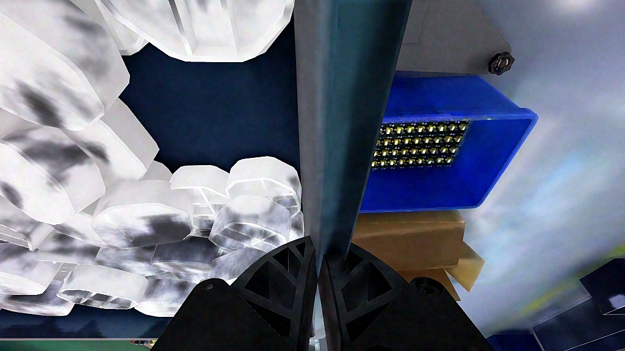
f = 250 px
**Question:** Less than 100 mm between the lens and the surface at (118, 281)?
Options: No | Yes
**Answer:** No

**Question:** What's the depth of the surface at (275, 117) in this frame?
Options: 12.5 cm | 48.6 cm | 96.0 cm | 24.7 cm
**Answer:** 12.5 cm

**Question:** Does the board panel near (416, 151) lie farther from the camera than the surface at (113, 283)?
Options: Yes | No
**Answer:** Yes

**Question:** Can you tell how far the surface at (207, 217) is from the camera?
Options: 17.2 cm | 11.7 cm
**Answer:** 17.2 cm

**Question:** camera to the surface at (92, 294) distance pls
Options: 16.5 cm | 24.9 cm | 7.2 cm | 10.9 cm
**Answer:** 16.5 cm

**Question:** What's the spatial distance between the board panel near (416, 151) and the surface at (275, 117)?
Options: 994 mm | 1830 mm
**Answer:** 994 mm

